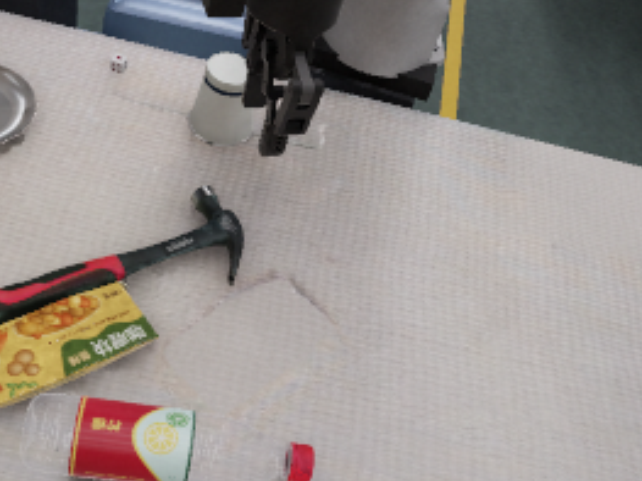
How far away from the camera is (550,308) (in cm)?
87.6

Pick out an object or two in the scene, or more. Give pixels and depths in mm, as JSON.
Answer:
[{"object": "white container", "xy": [216, 111], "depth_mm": 878}]

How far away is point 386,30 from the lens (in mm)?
991

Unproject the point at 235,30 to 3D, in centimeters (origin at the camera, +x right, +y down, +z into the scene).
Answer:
(-12.0, -29.2, 113.7)

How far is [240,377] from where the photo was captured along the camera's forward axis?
28.61 inches

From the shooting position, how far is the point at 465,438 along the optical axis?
0.745 m

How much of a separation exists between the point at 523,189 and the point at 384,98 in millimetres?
210

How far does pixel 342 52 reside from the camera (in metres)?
1.024

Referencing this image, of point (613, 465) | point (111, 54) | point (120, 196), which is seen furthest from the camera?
point (111, 54)

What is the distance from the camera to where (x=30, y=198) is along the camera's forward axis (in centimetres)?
79.7

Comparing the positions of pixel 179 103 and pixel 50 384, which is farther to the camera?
pixel 179 103

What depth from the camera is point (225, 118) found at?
0.884 m

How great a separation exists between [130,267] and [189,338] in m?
0.089

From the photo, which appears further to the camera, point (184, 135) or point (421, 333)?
point (184, 135)

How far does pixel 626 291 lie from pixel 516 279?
0.131 meters

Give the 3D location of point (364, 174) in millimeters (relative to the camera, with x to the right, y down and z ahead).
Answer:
(50, -75, 937)

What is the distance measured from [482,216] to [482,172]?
0.073m

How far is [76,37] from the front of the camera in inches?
38.04
